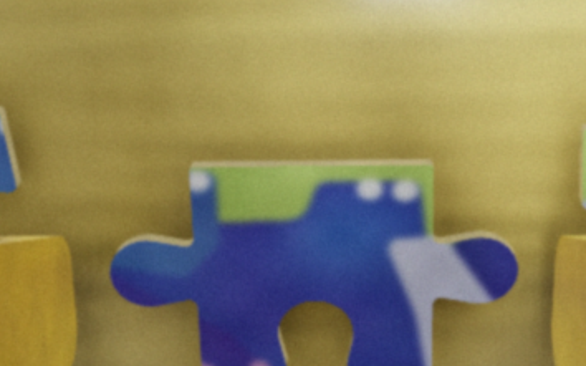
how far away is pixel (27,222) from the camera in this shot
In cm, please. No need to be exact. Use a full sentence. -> The depth of pixel (27,222) is 15 cm.
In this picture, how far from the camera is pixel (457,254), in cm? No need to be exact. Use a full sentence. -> Looking through the camera, pixel (457,254) is about 14 cm away.
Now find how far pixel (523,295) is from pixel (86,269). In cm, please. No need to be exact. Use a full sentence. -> Measured in 3D, the distance from pixel (86,269) to pixel (523,295) is 6 cm.
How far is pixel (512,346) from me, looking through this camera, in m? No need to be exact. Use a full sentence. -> The camera is separated from pixel (512,346) by 0.15 m.
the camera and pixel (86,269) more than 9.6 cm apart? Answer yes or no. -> yes
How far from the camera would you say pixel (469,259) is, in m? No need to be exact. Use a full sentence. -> The distance from the camera to pixel (469,259) is 0.14 m.
